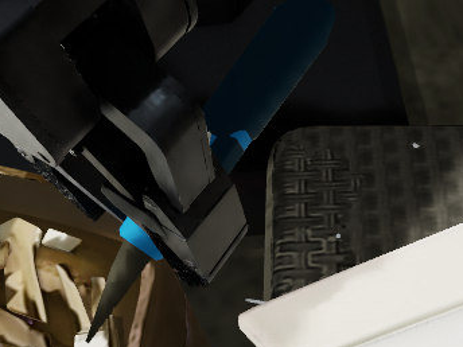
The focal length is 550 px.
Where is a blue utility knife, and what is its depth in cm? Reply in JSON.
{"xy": [261, 61], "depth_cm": 26.4}
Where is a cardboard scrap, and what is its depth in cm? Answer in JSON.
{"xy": [12, 330], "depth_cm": 40.8}
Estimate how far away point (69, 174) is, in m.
0.209
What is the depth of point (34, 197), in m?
0.429
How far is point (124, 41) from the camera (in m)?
0.135
